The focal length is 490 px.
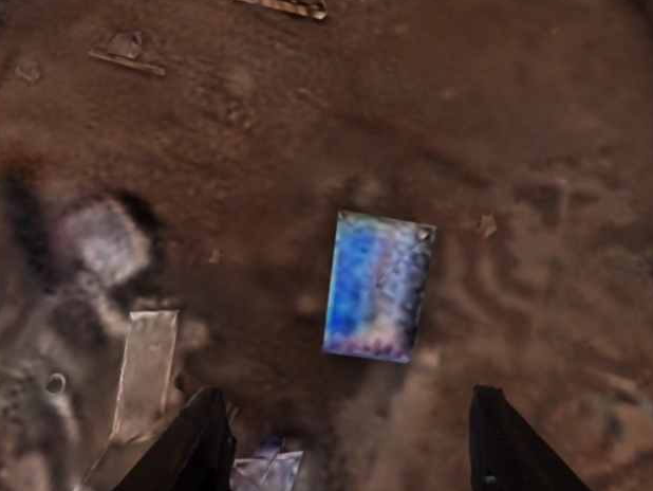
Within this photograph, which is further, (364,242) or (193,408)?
(364,242)

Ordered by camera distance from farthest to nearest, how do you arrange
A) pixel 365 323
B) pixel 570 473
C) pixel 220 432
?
pixel 365 323, pixel 220 432, pixel 570 473

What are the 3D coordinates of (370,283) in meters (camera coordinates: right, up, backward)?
(0.011, -0.009, -0.124)

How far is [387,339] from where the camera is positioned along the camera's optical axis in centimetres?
11.9

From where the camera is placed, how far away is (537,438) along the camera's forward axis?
78 millimetres

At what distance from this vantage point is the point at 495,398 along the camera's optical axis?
89mm

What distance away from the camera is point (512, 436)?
0.078 m

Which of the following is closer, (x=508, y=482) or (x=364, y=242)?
(x=508, y=482)

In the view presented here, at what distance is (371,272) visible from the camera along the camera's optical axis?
0.410 feet

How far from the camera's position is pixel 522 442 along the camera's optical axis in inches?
3.02

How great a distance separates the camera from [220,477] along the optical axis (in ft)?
0.298

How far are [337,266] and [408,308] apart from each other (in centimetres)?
2.1

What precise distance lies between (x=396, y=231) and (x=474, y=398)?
0.162ft

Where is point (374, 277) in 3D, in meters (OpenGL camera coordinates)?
(0.012, -0.008, -0.124)

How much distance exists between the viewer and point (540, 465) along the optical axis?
0.071 m

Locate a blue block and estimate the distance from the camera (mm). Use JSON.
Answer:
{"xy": [369, 246], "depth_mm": 127}

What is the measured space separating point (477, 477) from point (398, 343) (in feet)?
0.117
